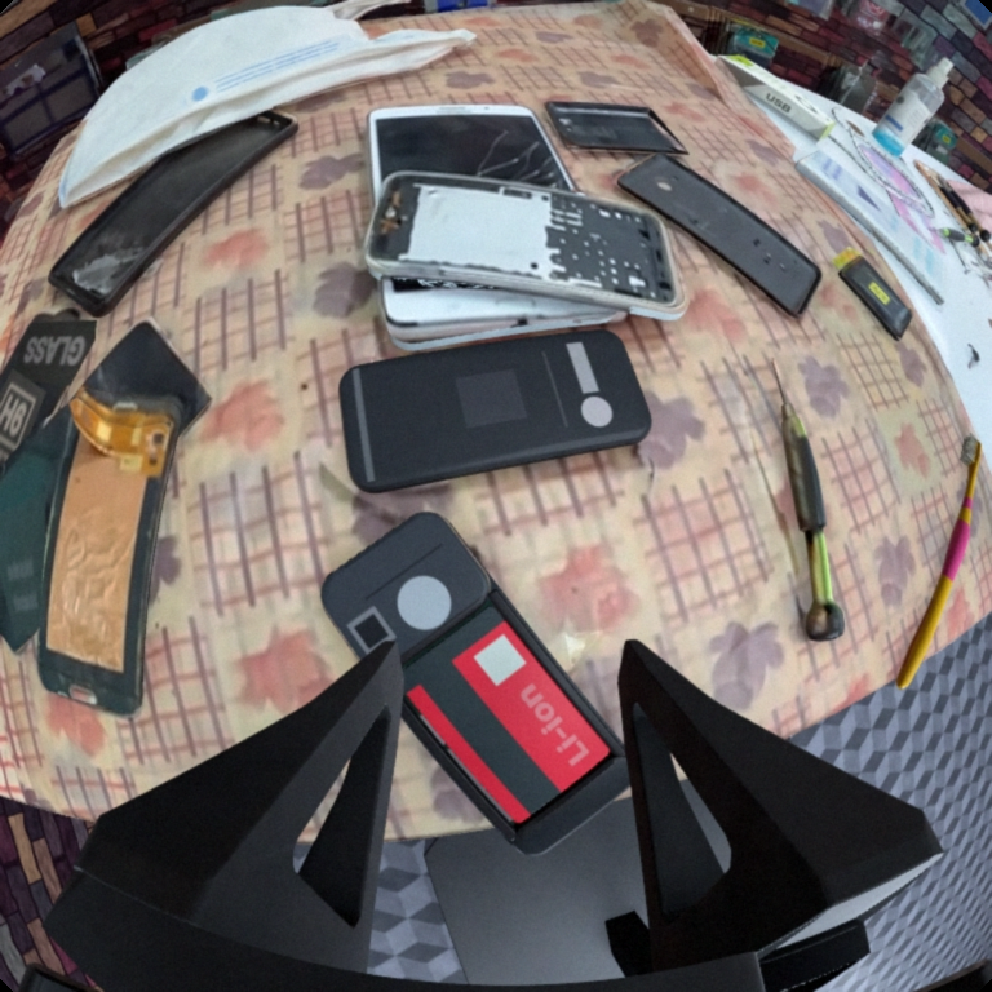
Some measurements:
To reach the white carry bag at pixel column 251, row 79, the hand has to go left.
Relative to where the gripper currently aims, the black phone case at pixel column 150, row 200 lies 22.4 cm to the left and 16.2 cm up.
In the wrist camera view, aligning the jaws with the phone display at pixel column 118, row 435 takes a move of 16.5 cm to the left and 3.6 cm up.
